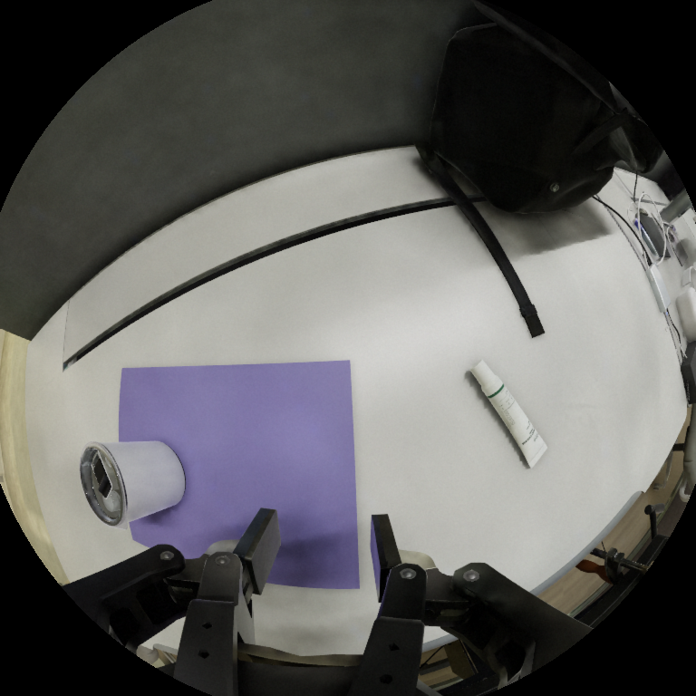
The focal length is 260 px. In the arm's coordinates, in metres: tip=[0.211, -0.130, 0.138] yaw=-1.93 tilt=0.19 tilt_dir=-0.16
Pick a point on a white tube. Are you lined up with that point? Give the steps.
White tube: pixel (511, 413)
Where the gripper would land: (342, 469)
Error right in the image ≈ 0.175 m
Error up in the image ≈ 0.046 m
Image right, in the arm's axes = (cos(yaw), sin(yaw)) = (cos(-1.93), sin(-1.93)) = (-0.352, -0.936)
Image up, in the arm's axes = (-sin(yaw), cos(yaw)) = (0.936, -0.352)
Move = error right × image right + error up × image up = 0.175 × (-0.352, -0.936) + 0.046 × (0.936, -0.352) = (-0.019, -0.180) m
Target = tip + move = (0.211, -0.130) + (-0.019, -0.180) = (0.192, -0.310) m
Distance to move = √((-0.019)² + (-0.180)²) = 0.181 m
Lined up (within 0.02 m)? 0.181 ≥ 0.02, so no
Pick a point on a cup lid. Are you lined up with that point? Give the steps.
Cup lid: pixel (111, 513)
Where the gripper would land: (342, 469)
Error right in the image ≈ -0.219 m
Error up in the image ≈ -0.062 m
Image right, in the arm's axes = (cos(yaw), sin(yaw)) = (cos(-1.93), sin(-1.93)) = (-0.352, -0.936)
Image up, in the arm's axes = (-sin(yaw), cos(yaw)) = (0.936, -0.352)
Move = error right × image right + error up × image up = -0.219 × (-0.352, -0.936) + (-0.062) × (0.936, -0.352) = (0.019, 0.227) m
Target = tip + move = (0.211, -0.130) + (0.019, 0.227) = (0.230, 0.097) m
Distance to move = √(0.019² + 0.227²) = 0.228 m
Lined up (within 0.02 m)? 0.228 ≥ 0.02, so no
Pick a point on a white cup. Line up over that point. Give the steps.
White cup: pixel (144, 491)
Where the gripper would land: (342, 469)
Error right in the image ≈ -0.183 m
Error up in the image ≈ -0.032 m
Image right, in the arm's axes = (cos(yaw), sin(yaw)) = (cos(-1.93), sin(-1.93)) = (-0.352, -0.936)
Image up, in the arm's axes = (-sin(yaw), cos(yaw)) = (0.936, -0.352)
Move = error right × image right + error up × image up = -0.183 × (-0.352, -0.936) + (-0.032) × (0.936, -0.352) = (0.034, 0.183) m
Target = tip + move = (0.211, -0.130) + (0.034, 0.183) = (0.245, 0.053) m
Distance to move = √(0.034² + 0.183²) = 0.186 m
Lined up before moving (within 0.02 m)? 0.186 ≥ 0.02, so no
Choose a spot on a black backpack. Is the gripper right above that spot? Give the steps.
Black backpack: pixel (498, 118)
Where the gripper would land: (342, 469)
Error right in the image ≈ 0.201 m
Error up in the image ≈ 0.380 m
Image right, in the arm's axes = (cos(yaw), sin(yaw)) = (cos(-1.93), sin(-1.93)) = (-0.352, -0.936)
Image up, in the arm's axes = (-sin(yaw), cos(yaw)) = (0.936, -0.352)
Move = error right × image right + error up × image up = 0.201 × (-0.352, -0.936) + 0.380 × (0.936, -0.352) = (0.285, -0.322) m
Target = tip + move = (0.211, -0.130) + (0.285, -0.322) = (0.496, -0.452) m
Distance to move = √(0.285² + (-0.322)²) = 0.430 m
Lined up (within 0.02 m)? 0.430 ≥ 0.02, so no
